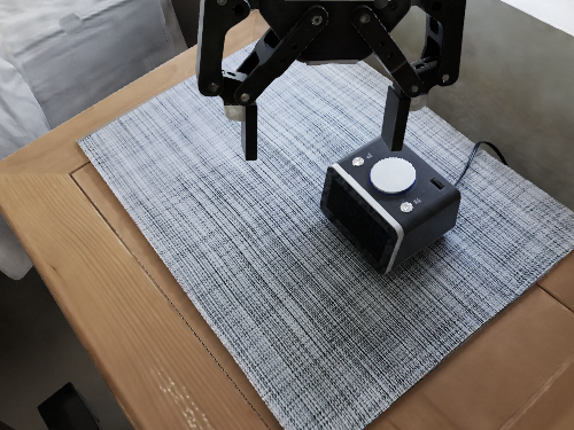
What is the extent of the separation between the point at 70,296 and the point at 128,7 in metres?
0.536

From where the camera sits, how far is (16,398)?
114.8 cm

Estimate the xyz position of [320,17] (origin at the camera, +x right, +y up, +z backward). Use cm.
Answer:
(1.8, 10.3, -29.8)

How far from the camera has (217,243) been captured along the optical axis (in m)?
0.568

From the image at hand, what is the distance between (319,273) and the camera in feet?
1.766

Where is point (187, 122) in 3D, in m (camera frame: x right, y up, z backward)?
(-0.116, 0.109, -0.669)

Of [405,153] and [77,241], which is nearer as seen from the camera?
[405,153]

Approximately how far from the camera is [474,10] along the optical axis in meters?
0.598

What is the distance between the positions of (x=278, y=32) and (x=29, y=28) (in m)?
0.659

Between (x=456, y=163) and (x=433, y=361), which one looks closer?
(x=433, y=361)

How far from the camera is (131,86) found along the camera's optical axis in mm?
719

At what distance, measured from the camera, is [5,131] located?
2.827 feet

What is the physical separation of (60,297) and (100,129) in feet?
0.719

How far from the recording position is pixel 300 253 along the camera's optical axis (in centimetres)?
55.2

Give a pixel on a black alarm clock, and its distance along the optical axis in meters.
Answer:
(367, 210), 0.502 meters

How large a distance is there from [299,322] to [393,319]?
0.268ft

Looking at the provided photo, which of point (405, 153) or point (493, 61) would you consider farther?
point (493, 61)

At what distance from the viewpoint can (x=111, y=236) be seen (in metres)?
0.589
